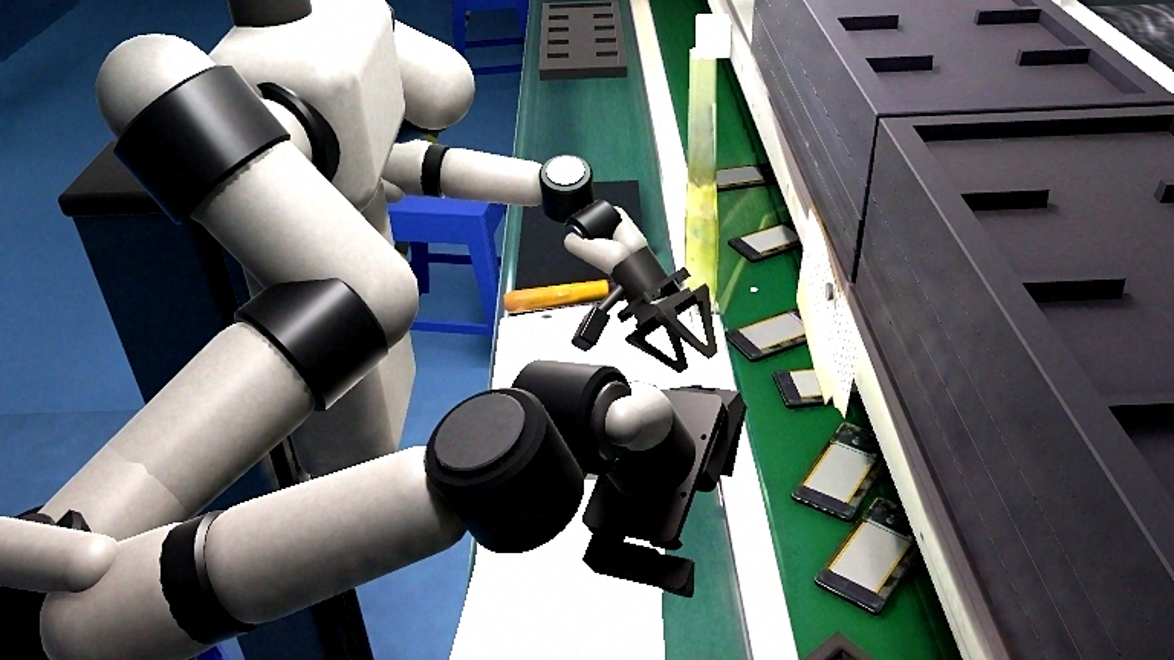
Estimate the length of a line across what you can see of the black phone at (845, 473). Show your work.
Actual size ≈ 7.8 cm
Opposite edges: (817, 456), (871, 489)
Size in pixels = sqrt((871 - 817)^2 + (489 - 456)^2) = 63 px
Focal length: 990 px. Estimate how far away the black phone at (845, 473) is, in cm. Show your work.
Depth = focal length * actual size / size in pixels = 990 * 7.8 / 63 = 122.6 cm
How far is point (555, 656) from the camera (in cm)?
99.8
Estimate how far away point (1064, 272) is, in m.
0.51
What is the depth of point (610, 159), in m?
1.93
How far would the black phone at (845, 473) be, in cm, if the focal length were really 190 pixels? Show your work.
Depth = focal length * actual size / size in pixels = 190 * 7.8 / 63 = 23.5 cm
